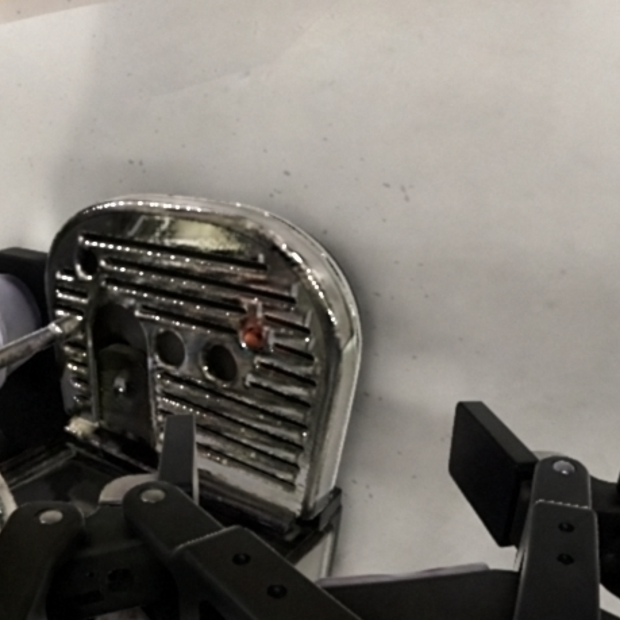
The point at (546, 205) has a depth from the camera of 0.25 m.
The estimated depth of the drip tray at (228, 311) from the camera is 0.29 m.
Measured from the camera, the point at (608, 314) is 0.25 m away.
